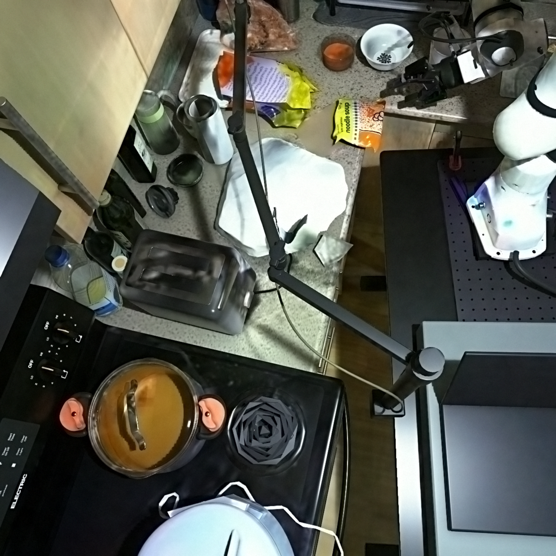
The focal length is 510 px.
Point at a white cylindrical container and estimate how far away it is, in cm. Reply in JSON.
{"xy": [207, 110], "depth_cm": 130.4}
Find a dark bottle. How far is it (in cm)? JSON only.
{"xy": [134, 157], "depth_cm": 131.0}
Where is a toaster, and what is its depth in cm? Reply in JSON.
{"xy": [165, 279], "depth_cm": 112.3}
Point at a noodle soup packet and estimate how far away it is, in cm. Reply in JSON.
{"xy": [365, 131], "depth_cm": 136.9}
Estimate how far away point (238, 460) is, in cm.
110.4
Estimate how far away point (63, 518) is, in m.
1.10
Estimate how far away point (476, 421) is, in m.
1.03
